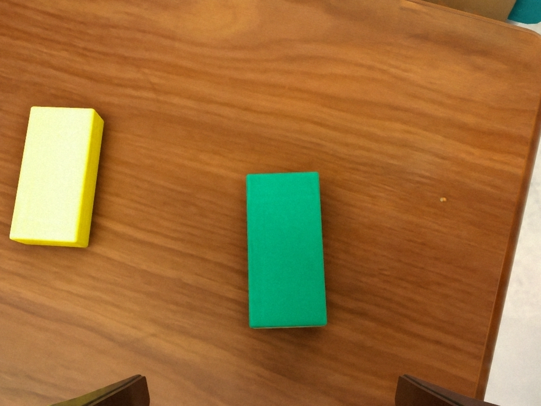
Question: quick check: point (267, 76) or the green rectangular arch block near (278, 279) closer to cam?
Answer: The green rectangular arch block near (278, 279).

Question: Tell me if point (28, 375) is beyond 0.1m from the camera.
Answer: Yes.

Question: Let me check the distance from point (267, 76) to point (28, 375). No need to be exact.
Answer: 0.17m.

